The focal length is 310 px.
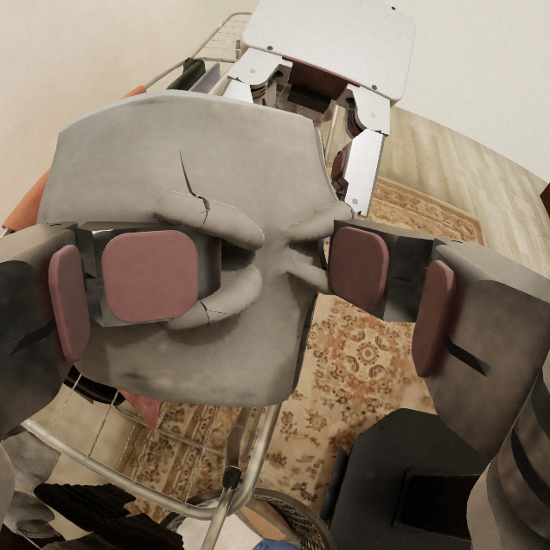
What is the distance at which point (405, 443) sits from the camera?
0.723 metres

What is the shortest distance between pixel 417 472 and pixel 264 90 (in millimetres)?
912

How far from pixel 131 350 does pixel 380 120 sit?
0.253 m

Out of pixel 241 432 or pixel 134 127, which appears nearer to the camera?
pixel 134 127

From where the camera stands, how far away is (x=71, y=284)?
0.068 metres

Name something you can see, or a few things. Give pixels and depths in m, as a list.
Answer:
- metal drying rack (213, 514): 0.235 m
- gray cloth (228, 194): 0.115 m
- black sock (72, 505): 0.207 m

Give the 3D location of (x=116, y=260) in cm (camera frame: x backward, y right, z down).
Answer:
(-8.6, -4.9, -0.5)

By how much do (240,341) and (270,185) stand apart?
7.7 cm

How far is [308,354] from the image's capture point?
1.121m

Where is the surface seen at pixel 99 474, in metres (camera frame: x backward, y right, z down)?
(-0.241, -0.182, 0.210)

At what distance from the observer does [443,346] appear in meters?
0.066

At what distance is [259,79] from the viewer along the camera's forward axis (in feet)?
0.726

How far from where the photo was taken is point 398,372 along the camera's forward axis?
3.662 ft

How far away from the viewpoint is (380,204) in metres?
1.642

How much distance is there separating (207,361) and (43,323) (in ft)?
0.316

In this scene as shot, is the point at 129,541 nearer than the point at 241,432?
Yes

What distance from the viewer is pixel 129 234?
8.6 cm

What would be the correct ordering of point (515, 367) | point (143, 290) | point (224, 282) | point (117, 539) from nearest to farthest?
1. point (515, 367)
2. point (143, 290)
3. point (224, 282)
4. point (117, 539)
